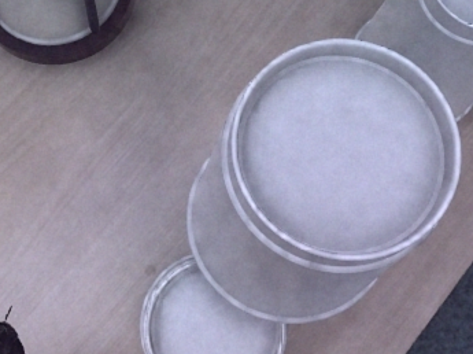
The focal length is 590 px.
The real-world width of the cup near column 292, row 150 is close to 5.9 cm.
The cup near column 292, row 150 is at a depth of 15.5 cm.
